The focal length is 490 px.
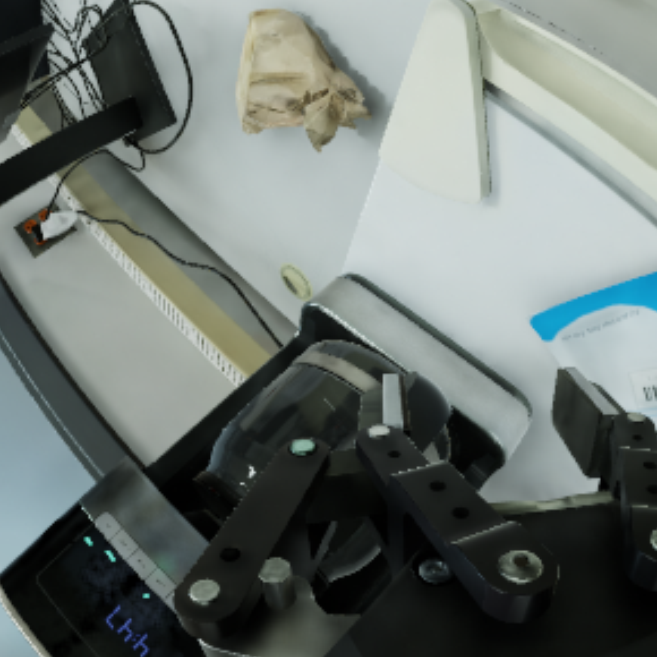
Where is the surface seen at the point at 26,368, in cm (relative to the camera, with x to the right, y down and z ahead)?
(-52.6, 7.2, 73.6)

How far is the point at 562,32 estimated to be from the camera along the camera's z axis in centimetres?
20.0

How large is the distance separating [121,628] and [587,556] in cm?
26.4

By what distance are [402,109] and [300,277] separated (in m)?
0.477

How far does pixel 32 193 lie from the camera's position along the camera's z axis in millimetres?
923

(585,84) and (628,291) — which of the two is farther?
(628,291)

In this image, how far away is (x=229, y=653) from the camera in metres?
0.068

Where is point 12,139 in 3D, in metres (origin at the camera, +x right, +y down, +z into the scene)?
(-0.812, -0.457, 0.994)

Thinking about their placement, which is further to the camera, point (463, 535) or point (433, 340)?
point (433, 340)

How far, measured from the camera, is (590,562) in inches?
2.73

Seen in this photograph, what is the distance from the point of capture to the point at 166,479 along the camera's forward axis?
1.125 feet

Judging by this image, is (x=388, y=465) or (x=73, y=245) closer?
(x=388, y=465)

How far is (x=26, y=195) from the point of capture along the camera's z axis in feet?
3.007

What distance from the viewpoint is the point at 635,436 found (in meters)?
0.102

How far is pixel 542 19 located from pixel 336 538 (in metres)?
0.293

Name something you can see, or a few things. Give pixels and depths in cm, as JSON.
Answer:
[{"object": "crumpled brown paper bag", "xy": [266, 98], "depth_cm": 43.6}]

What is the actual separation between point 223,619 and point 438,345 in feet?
1.021

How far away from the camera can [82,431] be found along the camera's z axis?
0.707m
